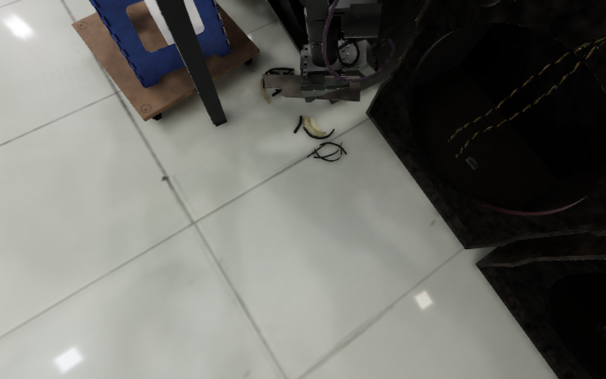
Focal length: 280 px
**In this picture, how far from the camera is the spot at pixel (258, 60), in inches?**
Its depth is about 36.9 in.

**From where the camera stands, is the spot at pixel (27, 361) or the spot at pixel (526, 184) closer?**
Pretty sure it's the spot at pixel (27, 361).

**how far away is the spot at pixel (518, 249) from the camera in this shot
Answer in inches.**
It's about 27.8 in away.

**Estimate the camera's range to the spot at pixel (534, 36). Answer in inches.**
Maybe 28.8 in.

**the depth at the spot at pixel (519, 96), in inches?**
33.0 in, roughly.

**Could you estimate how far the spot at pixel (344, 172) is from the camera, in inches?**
That's 33.4 in.

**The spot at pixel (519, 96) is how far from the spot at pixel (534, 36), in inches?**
6.6 in

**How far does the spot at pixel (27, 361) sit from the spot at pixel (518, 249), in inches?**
That's roughly 48.6 in.

